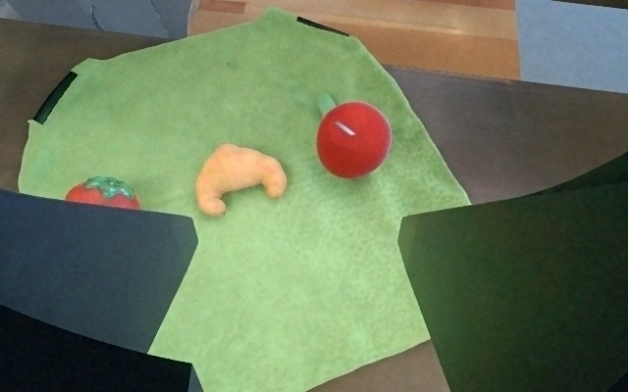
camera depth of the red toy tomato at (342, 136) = 204 millimeters
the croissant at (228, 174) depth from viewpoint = 220 millimeters
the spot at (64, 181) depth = 244 millimeters
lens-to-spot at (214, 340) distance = 209 millimeters
